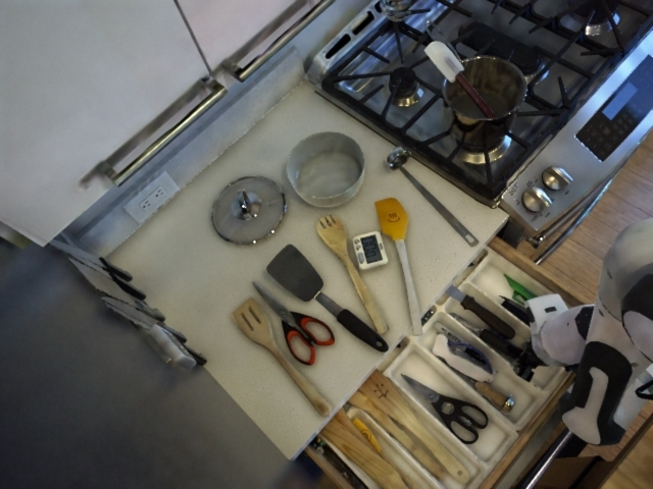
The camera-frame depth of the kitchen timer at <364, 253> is 107 centimetres.
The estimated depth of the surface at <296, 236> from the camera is 113 centimetres.
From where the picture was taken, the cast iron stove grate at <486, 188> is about 107 centimetres away.
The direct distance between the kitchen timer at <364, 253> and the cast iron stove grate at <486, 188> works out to 29 centimetres.
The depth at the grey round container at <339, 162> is 119 centimetres.
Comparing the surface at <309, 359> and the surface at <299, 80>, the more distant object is the surface at <299, 80>.
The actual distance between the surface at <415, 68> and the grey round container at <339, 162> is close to 36 centimetres.
